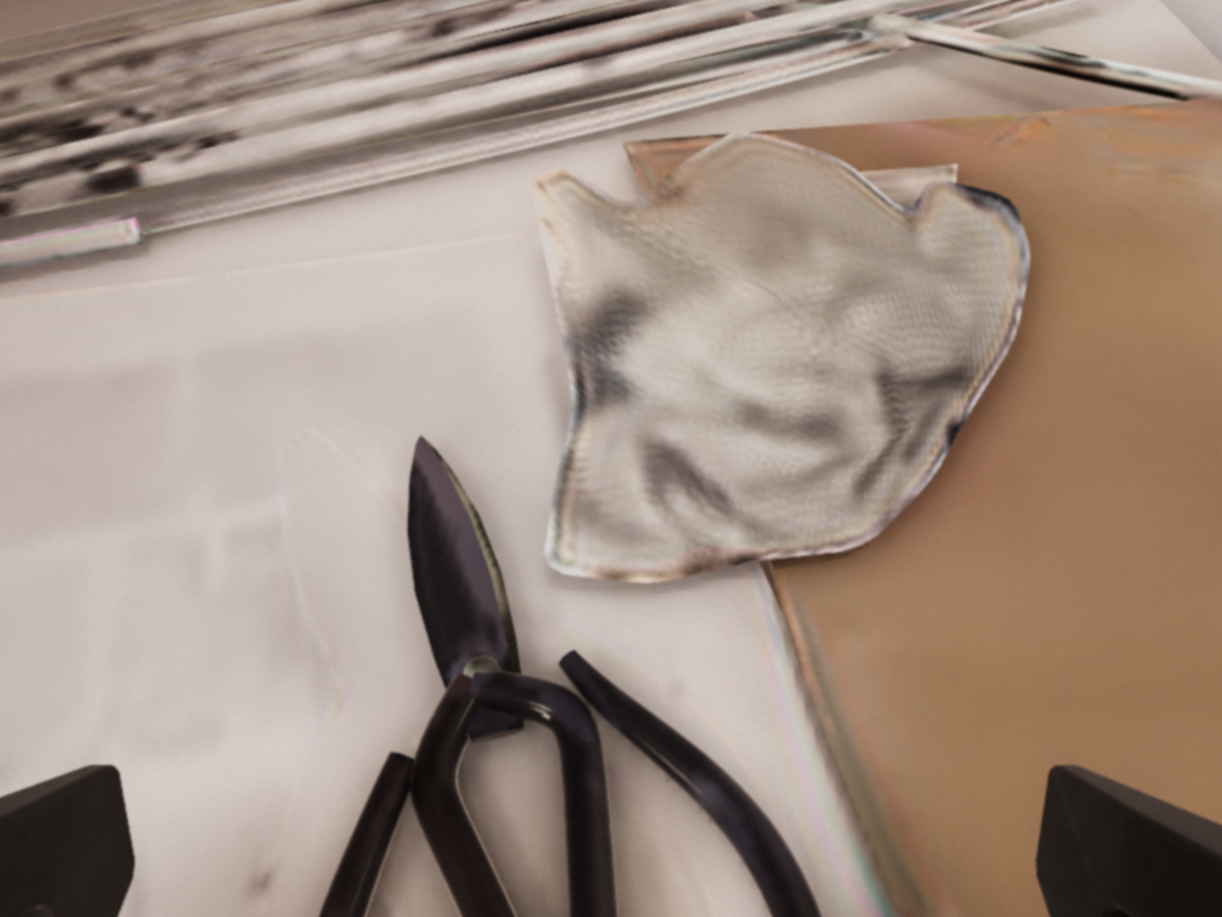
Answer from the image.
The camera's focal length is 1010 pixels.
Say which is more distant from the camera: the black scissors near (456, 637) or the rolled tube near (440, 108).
My answer is the rolled tube.
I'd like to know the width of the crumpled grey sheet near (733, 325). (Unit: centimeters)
About 9.9 centimeters across.
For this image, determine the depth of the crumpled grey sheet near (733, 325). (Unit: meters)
It's roughly 0.201 meters from the lens.
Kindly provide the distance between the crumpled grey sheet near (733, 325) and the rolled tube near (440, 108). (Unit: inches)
I get 5.7 inches.
